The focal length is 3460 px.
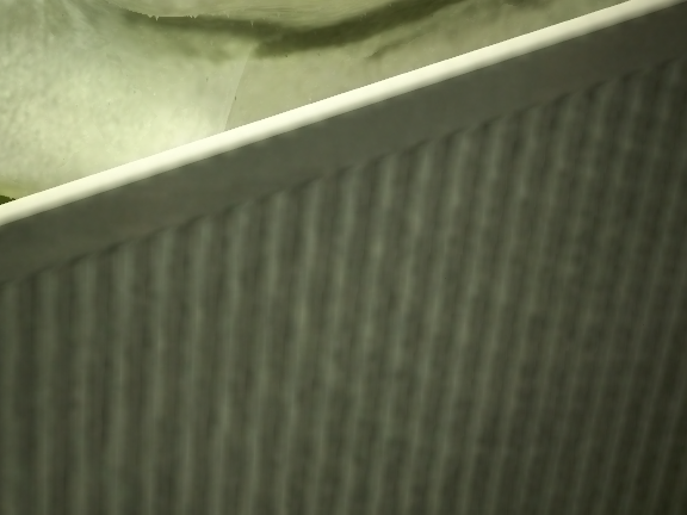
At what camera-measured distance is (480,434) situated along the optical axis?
23.93 inches

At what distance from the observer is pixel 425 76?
529 mm

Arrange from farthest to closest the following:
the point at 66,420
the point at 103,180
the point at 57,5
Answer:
the point at 57,5, the point at 66,420, the point at 103,180

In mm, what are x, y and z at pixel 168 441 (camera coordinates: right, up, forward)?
(-28, -30, 564)

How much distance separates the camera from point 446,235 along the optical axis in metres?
0.561

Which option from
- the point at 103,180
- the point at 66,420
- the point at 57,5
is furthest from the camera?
the point at 57,5

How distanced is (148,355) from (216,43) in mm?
125

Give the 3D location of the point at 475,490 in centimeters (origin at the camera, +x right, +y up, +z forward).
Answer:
(2.4, -4.2, 62.1)

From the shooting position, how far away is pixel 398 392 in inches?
23.07

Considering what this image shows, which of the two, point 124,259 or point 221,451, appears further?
point 221,451

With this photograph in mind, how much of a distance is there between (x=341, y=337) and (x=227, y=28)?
0.105 meters

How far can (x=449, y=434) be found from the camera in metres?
0.603

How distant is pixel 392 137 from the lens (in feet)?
1.754

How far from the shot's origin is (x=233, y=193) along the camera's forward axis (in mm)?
525

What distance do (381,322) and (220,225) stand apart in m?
0.049

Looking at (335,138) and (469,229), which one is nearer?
(335,138)

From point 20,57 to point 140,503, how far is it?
0.123 meters

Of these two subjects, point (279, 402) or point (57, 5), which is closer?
point (279, 402)

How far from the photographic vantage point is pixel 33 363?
532mm

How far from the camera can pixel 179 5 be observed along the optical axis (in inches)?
24.47

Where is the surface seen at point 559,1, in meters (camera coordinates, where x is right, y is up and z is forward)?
(0.042, 0.050, 0.678)

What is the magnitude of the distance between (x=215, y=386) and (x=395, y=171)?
49 mm

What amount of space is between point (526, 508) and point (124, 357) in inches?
4.68
